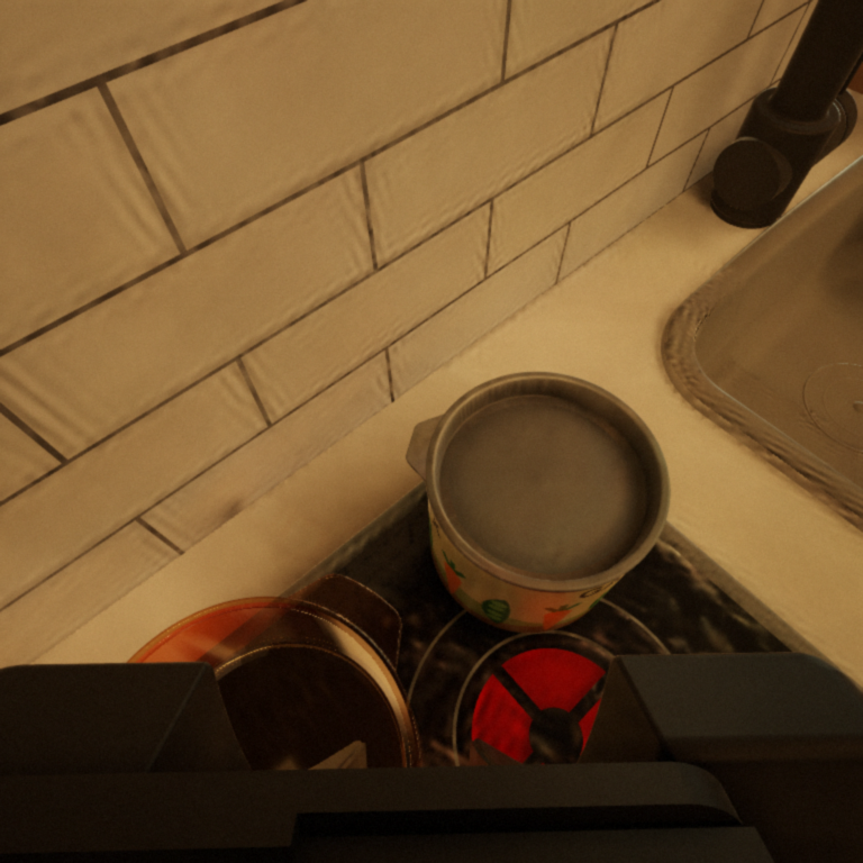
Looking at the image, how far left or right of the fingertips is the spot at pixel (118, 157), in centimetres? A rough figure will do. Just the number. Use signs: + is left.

5

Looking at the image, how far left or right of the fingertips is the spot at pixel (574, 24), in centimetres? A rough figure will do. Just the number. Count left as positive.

-5

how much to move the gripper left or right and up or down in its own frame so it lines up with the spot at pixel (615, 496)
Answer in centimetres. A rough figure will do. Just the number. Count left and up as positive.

-6, 6

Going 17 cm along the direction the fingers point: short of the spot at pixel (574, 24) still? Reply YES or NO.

NO.

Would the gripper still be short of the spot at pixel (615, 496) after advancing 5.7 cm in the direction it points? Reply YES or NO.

NO.

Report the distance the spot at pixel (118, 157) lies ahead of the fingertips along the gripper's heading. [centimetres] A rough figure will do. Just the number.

1

